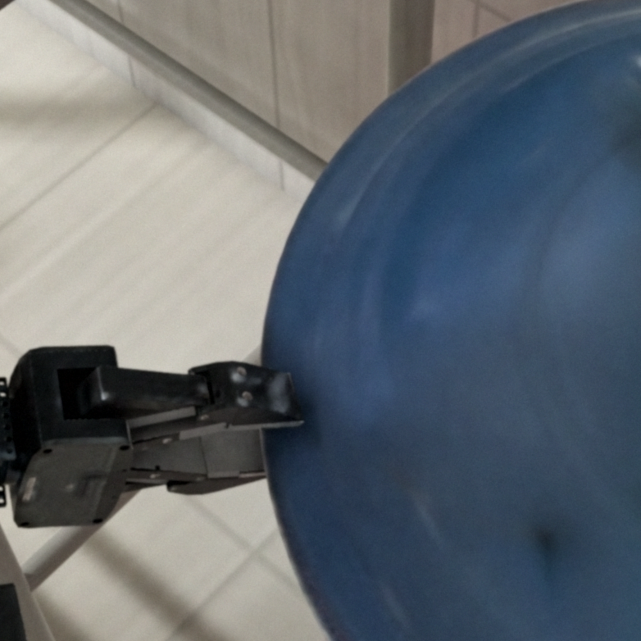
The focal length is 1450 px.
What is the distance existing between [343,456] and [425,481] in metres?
0.047

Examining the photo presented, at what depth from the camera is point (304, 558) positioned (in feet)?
2.229

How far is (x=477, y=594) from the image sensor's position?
64.1 cm

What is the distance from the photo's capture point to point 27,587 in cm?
119.1

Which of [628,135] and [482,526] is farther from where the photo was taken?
[628,135]

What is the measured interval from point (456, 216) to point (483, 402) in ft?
0.367

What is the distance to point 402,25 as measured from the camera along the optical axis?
1.157 m

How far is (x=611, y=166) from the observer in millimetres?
769

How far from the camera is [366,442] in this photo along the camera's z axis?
689 millimetres

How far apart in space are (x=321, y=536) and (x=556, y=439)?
0.119m

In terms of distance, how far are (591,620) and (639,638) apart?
21 millimetres

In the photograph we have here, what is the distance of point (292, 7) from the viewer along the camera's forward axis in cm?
142.3

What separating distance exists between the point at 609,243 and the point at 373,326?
130mm

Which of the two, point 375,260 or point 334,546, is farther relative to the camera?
point 375,260

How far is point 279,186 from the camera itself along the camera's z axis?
5.563 feet

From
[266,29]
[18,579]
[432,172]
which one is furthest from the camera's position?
[266,29]

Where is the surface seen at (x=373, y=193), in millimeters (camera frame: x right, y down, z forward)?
(29, -68, 781)

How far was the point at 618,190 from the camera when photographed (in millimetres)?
758

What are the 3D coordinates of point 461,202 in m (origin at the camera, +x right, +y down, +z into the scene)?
(0.074, -0.062, 0.752)

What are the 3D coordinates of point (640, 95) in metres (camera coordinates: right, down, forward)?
(0.176, -0.124, 0.797)

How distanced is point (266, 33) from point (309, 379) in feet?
2.724

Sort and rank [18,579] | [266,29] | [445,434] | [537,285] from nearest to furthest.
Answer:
[445,434], [537,285], [18,579], [266,29]
